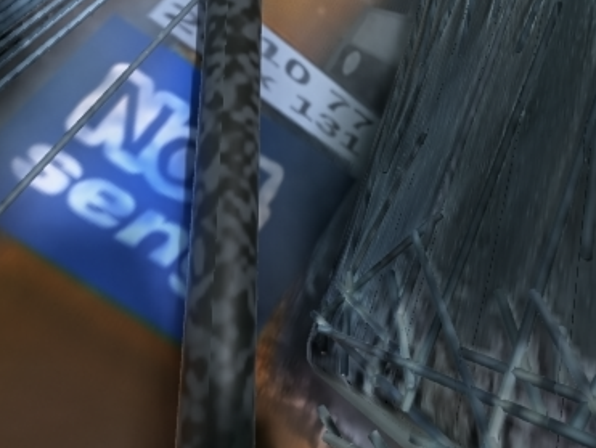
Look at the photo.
Give me the depth of the spot at pixel 432,137. Use cm. Return JSON.
=> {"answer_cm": 14.6}
So how far away from us is the spot at pixel 155,338 in this picture? Use cm. Return JSON.
=> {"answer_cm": 13.5}
distance from the spot at pixel 518,50 to the spot at pixel 452,154? Use cm. Return JSON.
=> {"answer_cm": 3.6}
Work out how far the spot at pixel 241,432 is from the spot at pixel 432,137. Use cm. Return JSON.
=> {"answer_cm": 9.3}
